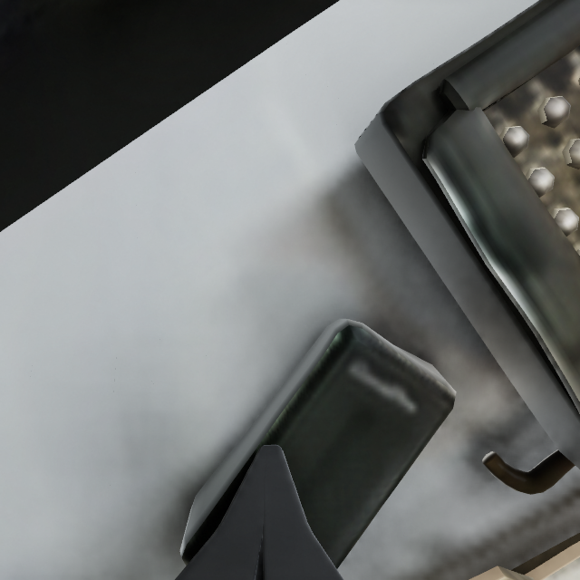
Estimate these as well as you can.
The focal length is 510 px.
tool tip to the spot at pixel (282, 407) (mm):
13
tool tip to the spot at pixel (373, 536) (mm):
53
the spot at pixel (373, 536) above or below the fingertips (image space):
below
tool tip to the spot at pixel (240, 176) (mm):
74
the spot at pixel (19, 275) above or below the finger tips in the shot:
above
